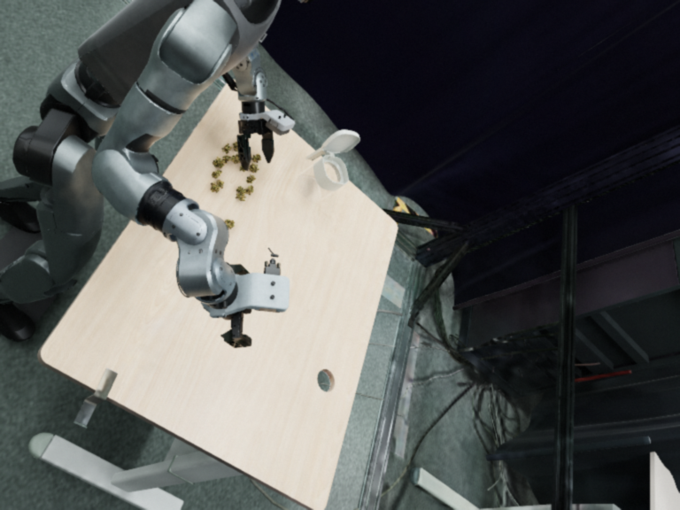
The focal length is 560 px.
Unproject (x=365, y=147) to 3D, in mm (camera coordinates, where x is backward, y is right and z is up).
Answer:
(-2604, 117, 500)

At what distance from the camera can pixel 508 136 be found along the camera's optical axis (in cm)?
240.5

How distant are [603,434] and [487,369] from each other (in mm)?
538

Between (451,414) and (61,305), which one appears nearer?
(61,305)

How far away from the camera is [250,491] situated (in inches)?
66.26

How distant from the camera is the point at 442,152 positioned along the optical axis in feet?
8.136

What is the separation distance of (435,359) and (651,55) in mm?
1446

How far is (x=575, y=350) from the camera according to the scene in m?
2.328

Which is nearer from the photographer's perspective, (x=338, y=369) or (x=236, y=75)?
(x=236, y=75)

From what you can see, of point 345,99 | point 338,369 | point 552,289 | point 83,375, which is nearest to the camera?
point 83,375

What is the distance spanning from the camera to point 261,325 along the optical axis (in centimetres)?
114.1

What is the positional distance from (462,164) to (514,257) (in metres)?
0.485

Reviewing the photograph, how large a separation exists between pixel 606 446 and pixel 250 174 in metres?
1.746

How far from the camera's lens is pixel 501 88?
87.84 inches

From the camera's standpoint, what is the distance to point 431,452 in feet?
7.412

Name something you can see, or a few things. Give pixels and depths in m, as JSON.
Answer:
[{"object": "clear jar", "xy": [333, 169], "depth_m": 1.365}]

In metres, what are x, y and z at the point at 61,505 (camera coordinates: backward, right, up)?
(-1.350, -0.671, -0.603)

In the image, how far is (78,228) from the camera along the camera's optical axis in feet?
3.244
